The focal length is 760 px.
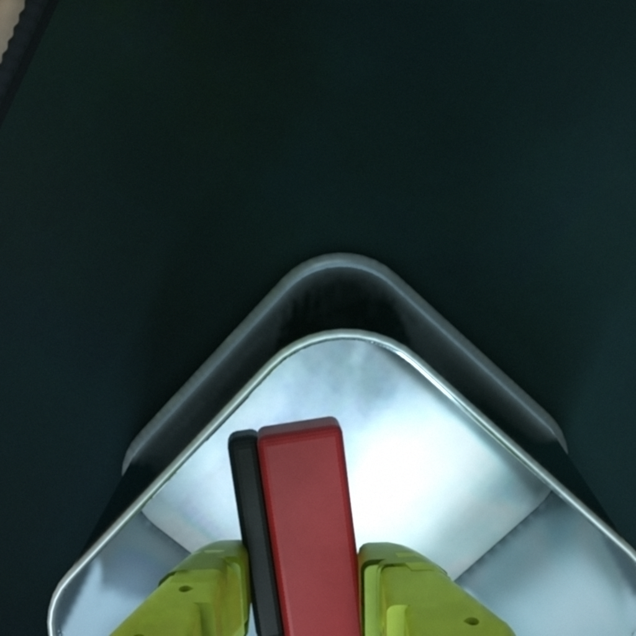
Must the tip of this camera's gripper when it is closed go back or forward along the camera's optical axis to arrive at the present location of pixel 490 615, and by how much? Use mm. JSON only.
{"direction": "back", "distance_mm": 23}

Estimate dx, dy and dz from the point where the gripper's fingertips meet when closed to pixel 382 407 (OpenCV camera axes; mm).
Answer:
(7, -19, 23)

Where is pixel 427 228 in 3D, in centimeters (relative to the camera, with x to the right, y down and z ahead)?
(1.8, -1.5, 12.6)

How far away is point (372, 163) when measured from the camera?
12.3cm

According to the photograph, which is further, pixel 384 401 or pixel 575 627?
pixel 384 401

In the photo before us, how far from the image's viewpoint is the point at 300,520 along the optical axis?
0.101 metres

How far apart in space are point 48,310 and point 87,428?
0.023 meters

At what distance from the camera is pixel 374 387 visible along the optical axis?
129 mm

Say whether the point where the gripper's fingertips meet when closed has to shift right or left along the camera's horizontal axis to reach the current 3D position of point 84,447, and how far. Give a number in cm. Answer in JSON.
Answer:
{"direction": "left", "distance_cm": 4.6}

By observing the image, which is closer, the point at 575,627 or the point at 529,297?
the point at 575,627

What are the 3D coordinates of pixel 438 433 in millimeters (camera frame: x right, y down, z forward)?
(21, 20, 131)

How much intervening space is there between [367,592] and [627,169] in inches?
3.08

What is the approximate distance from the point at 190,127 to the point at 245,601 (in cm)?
7.3

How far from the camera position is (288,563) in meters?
0.102

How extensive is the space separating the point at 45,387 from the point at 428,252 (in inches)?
2.82

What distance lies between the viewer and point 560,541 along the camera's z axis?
0.124 m

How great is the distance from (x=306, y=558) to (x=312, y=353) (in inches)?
1.46

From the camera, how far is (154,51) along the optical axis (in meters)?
0.119

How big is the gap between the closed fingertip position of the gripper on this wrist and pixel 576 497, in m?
0.034

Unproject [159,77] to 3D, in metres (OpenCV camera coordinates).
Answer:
(-0.025, -0.038, 0.120)

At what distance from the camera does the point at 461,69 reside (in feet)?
0.390

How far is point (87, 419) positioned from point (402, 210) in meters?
0.067

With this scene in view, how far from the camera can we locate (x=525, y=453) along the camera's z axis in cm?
9.1

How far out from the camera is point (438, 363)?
97 millimetres
